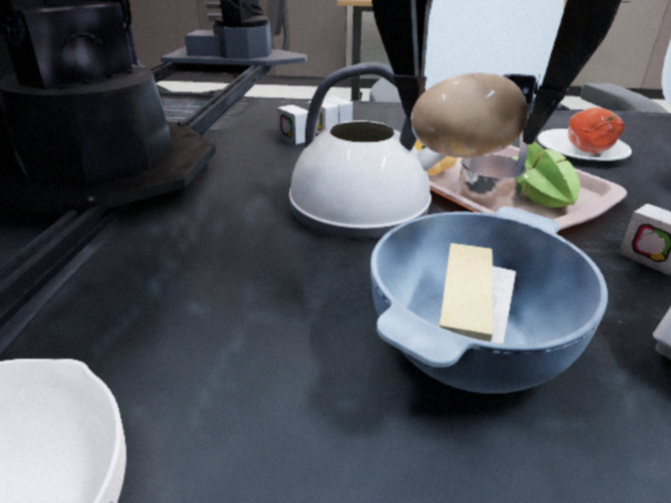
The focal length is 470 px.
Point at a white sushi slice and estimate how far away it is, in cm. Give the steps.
Pixel: (658, 247)
Opposite edges: (646, 265), (669, 212)
Size in pixels = sqrt((669 - 646)**2 + (265 - 212)**2) = 58 px
Actual size ~ 4.2 cm
Distance = focal length * actual size / size in pixels = 470 * 4.2 / 58 = 34.0 cm
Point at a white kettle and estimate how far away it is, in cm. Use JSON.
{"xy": [362, 187], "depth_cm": 35.4}
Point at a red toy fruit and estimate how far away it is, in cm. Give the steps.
Pixel: (609, 128)
Opposite edges: (572, 115), (615, 144)
Size in pixels = sqrt((615 - 572)**2 + (144 - 115)**2) = 52 px
Actual size ~ 5.5 cm
Distance = focal length * actual size / size in pixels = 470 * 5.5 / 52 = 49.7 cm
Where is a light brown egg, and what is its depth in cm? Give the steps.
Pixel: (455, 106)
Opposite edges: (411, 115), (527, 115)
Size in pixels = 527 - 411 = 116 px
Actual size ~ 5.7 cm
Distance = focal length * actual size / size in pixels = 470 * 5.7 / 116 = 23.1 cm
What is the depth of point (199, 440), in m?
0.216
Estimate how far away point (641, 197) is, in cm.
44.5
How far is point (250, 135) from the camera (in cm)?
57.9
